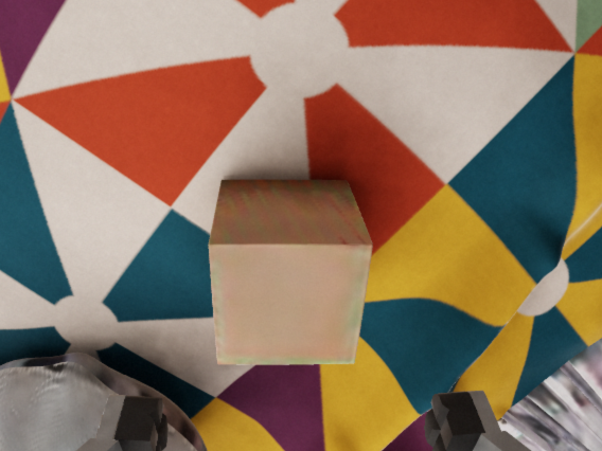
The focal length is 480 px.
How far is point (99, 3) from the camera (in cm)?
17.3
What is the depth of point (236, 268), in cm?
17.4
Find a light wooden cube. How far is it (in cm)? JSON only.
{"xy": [321, 250], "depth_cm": 17.0}
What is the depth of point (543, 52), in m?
0.181
